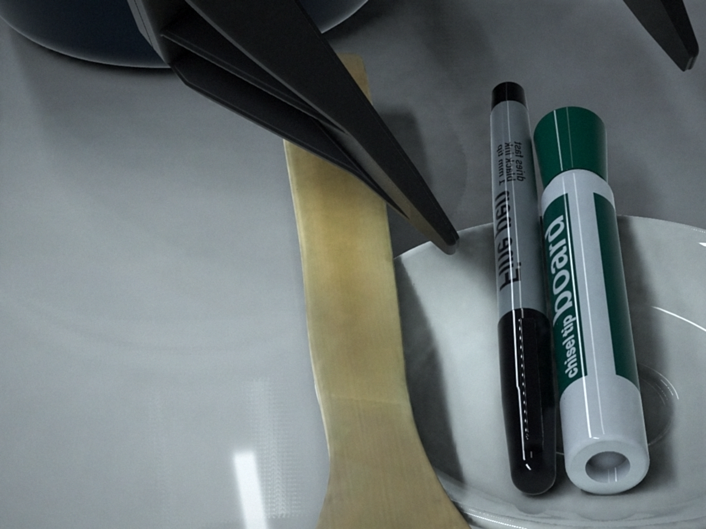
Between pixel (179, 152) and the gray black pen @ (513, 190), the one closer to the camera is the gray black pen @ (513, 190).
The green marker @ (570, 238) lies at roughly 46.9 cm from the camera.
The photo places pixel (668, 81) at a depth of 59.9 cm.
